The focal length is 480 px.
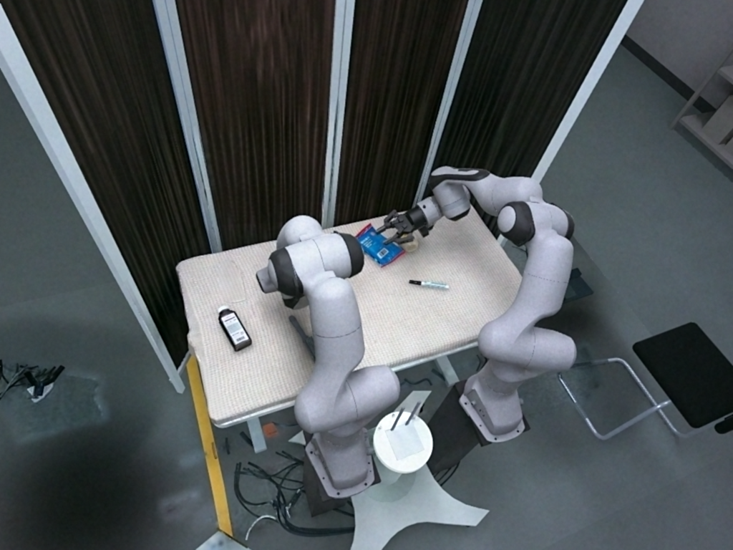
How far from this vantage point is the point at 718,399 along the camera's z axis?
6.208 ft

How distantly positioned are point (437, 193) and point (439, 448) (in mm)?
960

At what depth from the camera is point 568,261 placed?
1.190 m

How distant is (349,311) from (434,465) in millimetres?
1185

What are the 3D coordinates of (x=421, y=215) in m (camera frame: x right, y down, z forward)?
(0.192, -0.207, 1.676)

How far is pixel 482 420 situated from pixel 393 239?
658 mm

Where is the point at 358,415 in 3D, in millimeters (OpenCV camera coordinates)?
(-19, 318, 1097)

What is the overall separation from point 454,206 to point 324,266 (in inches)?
27.55

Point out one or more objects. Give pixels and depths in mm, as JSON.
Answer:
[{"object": "brown bottle", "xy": [227, 326], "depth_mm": 1546}]

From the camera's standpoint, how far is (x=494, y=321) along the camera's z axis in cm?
126.5

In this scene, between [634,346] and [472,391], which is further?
[634,346]

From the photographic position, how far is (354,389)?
109.3 centimetres

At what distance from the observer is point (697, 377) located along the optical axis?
1940mm

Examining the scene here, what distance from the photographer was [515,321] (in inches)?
48.27

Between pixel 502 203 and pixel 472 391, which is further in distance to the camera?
pixel 472 391

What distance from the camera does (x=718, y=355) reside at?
6.616 ft

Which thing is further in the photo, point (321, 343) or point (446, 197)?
point (446, 197)

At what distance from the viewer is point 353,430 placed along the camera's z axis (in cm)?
119.0
